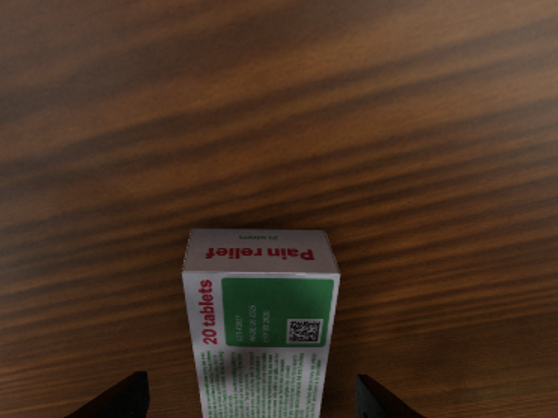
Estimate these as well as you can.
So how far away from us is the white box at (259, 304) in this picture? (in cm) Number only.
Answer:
11.7
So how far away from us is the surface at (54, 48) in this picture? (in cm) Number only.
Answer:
9.9
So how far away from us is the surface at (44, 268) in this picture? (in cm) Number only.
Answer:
13.9
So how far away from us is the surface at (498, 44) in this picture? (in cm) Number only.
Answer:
10.2
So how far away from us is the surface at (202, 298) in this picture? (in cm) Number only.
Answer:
11.5
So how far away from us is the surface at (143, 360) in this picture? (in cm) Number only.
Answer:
16.8
